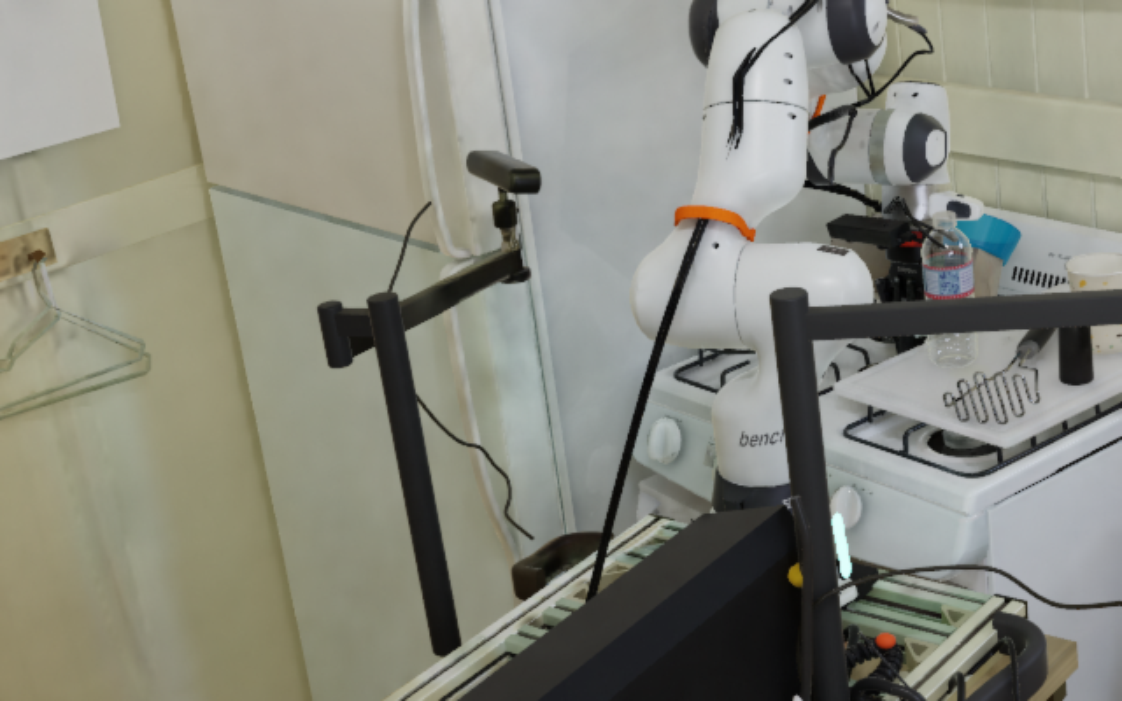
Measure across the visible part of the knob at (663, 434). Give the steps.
True size ≈ 6.1 cm
Edge pixels: (663, 417), (663, 462)
Size in the image = 462 - 417 = 45 px
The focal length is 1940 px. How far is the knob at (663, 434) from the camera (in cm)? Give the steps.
Depth = focal length * true size / size in the image = 1940 * 6.1 / 45 = 263.0 cm
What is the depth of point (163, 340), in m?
3.136
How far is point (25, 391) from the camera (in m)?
3.005
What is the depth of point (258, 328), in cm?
307.0
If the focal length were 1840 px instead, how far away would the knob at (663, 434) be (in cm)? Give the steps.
Depth = focal length * true size / size in the image = 1840 * 6.1 / 45 = 249.4 cm
